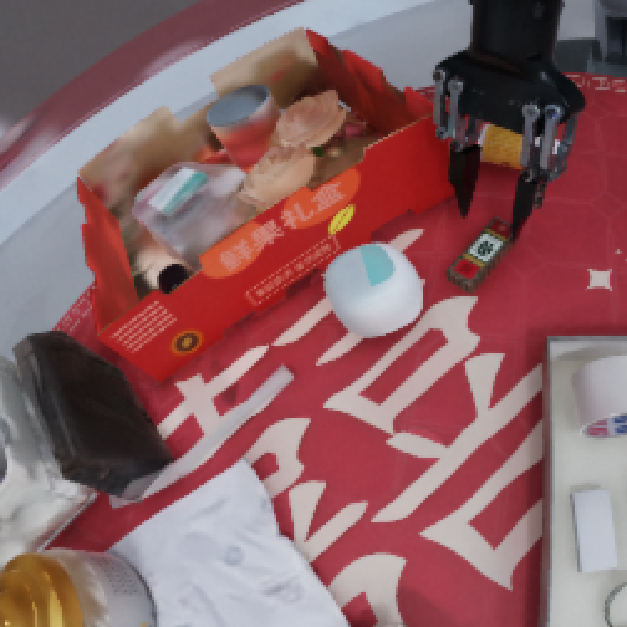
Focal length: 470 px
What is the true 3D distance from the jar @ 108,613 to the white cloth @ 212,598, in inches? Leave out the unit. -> 3.0
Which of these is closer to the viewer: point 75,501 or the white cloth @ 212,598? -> white cloth @ 212,598
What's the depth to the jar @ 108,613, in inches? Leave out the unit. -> 10.0
